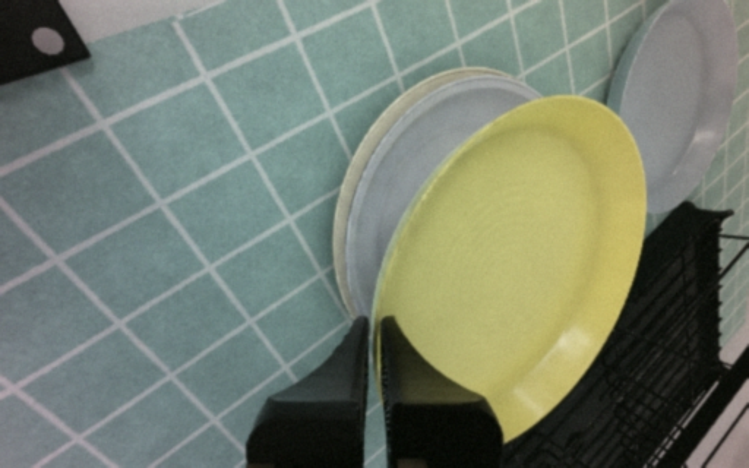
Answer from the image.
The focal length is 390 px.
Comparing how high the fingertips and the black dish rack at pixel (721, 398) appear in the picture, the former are higher.
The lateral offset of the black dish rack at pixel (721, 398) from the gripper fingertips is 24.3 cm right.
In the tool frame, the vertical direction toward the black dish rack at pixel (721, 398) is down.
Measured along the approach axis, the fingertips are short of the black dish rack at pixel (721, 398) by 8.9 cm.
